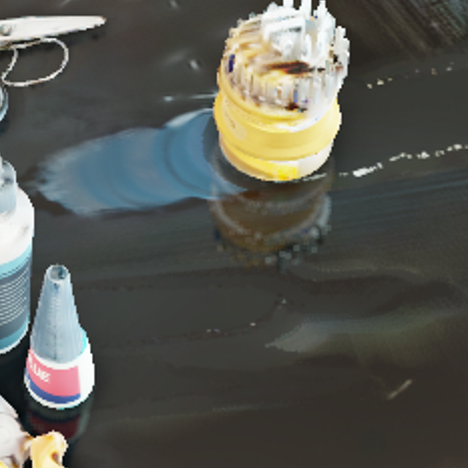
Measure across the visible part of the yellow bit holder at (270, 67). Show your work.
Actual size ≈ 5.5 cm
Edge pixels: (217, 75), (337, 93)
Size in the image = √((337 − 217)² + (93 − 75)²) = 121 px
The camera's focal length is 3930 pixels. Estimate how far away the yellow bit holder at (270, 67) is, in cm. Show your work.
Depth = focal length × actual size / size in the image = 3930 × 5.5 / 121 = 178.6 cm
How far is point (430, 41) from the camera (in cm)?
183.5
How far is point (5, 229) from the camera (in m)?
1.66
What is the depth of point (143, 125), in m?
1.80
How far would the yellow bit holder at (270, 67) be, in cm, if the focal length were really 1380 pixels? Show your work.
Depth = focal length × actual size / size in the image = 1380 × 5.5 / 121 = 62.7 cm
